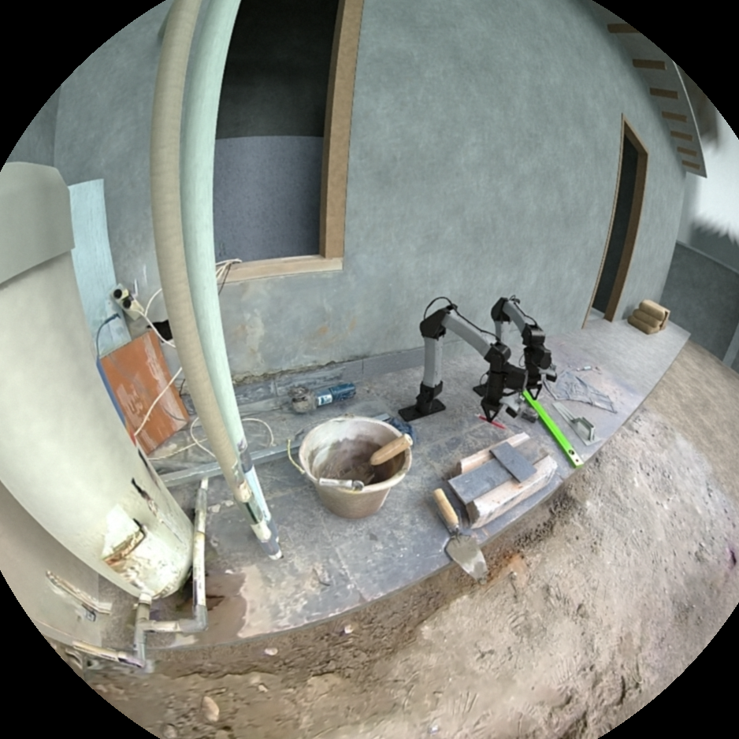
[request] The spot at pixel <579, 188> is how far from the camera in inches?
[reply] 52.7 inches
[request] The blue angle grinder at <306, 400> is how far from the camera in inches?
[reply] 43.4 inches
[request] The pale broken block at <510, 492> is how far from the camera in inches?
[reply] 29.6 inches
[request] The short grey tile at <503, 457> is how far from the camera in inches?
[reply] 33.4 inches
